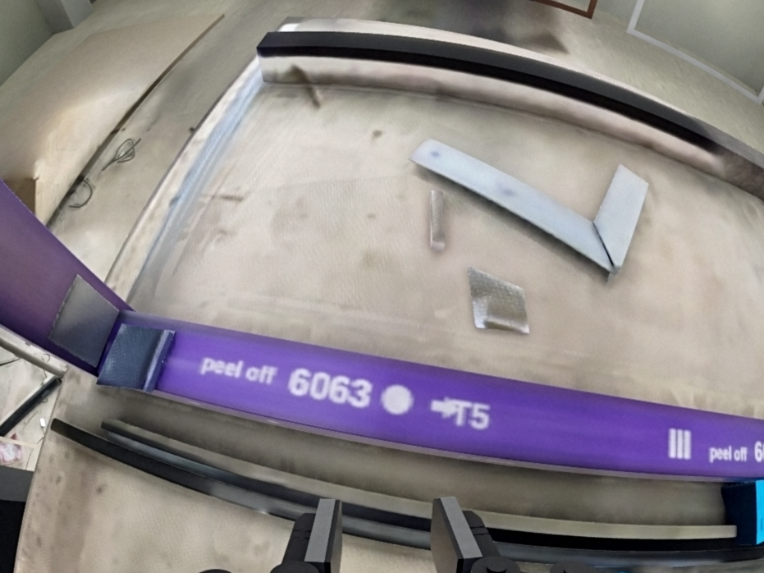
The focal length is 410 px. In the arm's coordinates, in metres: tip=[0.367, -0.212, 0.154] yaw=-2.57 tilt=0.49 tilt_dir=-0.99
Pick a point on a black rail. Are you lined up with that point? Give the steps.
Black rail: at (386, 523)
Going straight down, the gripper lands at: (377, 513)
Error right in the picture: about 0.005 m
Error up in the picture: about -0.007 m
Picture right, in the arm's axes = (cos(yaw), sin(yaw)) = (cos(-2.57), sin(-2.57)) = (-0.841, -0.541)
Picture up, in the arm's axes = (-sin(yaw), cos(yaw)) = (0.541, -0.841)
Move = error right * picture right + error up * picture up = 0.005 * (-0.841, -0.541) + (-0.007) * (0.541, -0.841) = (-0.008, 0.003) m
Goal = tip + move = (0.367, -0.212) + (-0.008, 0.003) = (0.359, -0.209) m
Distance to move = sqrt((-0.008)^2 + 0.003^2) = 0.009 m
Lined up (within 0.02 m)? 0.009 < 0.02, so yes
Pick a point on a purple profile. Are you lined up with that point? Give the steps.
Purple profile: at (255, 377)
Going straight down, the gripper lands at: (377, 513)
Error right in the picture: about -0.075 m
Error up in the picture: about 0.080 m
Picture right, in the arm's axes = (cos(yaw), sin(yaw)) = (cos(-2.57), sin(-2.57)) = (-0.841, -0.541)
Picture up, in the arm's axes = (-sin(yaw), cos(yaw)) = (0.541, -0.841)
Move = error right * picture right + error up * picture up = -0.075 * (-0.841, -0.541) + 0.080 * (0.541, -0.841) = (0.106, -0.027) m
Goal = tip + move = (0.367, -0.212) + (0.106, -0.027) = (0.473, -0.239) m
Distance to move = sqrt(0.106^2 + (-0.027)^2) = 0.109 m
Lined up (within 0.02 m)? 0.109 >= 0.02, so no
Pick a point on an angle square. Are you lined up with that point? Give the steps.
Angle square: at (617, 231)
Going straight down, the gripper lands at: (377, 513)
Error right in the picture: about 0.207 m
Error up in the picture: about 0.208 m
Picture right, in the arm's axes = (cos(yaw), sin(yaw)) = (cos(-2.57), sin(-2.57)) = (-0.841, -0.541)
Picture up, in the arm's axes = (-sin(yaw), cos(yaw)) = (0.541, -0.841)
Move = error right * picture right + error up * picture up = 0.207 * (-0.841, -0.541) + 0.208 * (0.541, -0.841) = (-0.062, -0.287) m
Goal = tip + move = (0.367, -0.212) + (-0.062, -0.287) = (0.305, -0.499) m
Distance to move = sqrt((-0.062)^2 + (-0.287)^2) = 0.294 m
Lined up (within 0.02 m)? 0.294 >= 0.02, so no
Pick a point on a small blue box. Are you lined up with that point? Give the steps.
Small blue box: at (740, 501)
Going straight down, the gripper lands at: (377, 513)
Error right in the picture: about 0.292 m
Error up in the picture: about -0.030 m (as if seen from straight overhead; perspective puts the point's pixel above the landing spot)
Picture right, in the arm's axes = (cos(yaw), sin(yaw)) = (cos(-2.57), sin(-2.57)) = (-0.841, -0.541)
Picture up, in the arm's axes = (-sin(yaw), cos(yaw)) = (0.541, -0.841)
Move = error right * picture right + error up * picture up = 0.292 * (-0.841, -0.541) + (-0.030) * (0.541, -0.841) = (-0.262, -0.133) m
Goal = tip + move = (0.367, -0.212) + (-0.262, -0.133) = (0.105, -0.345) m
Distance to move = sqrt((-0.262)^2 + (-0.133)^2) = 0.294 m
Lined up (within 0.02 m)? 0.294 >= 0.02, so no
